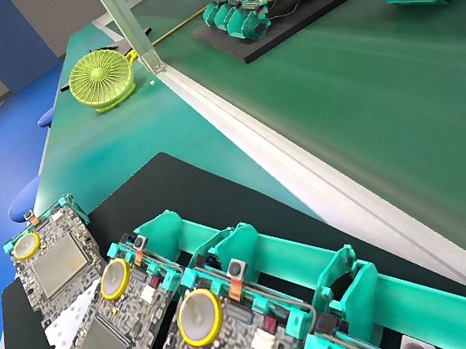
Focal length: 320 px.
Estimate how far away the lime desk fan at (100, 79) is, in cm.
69.0
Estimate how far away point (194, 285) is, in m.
0.167
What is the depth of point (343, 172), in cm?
25.0
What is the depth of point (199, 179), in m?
0.314
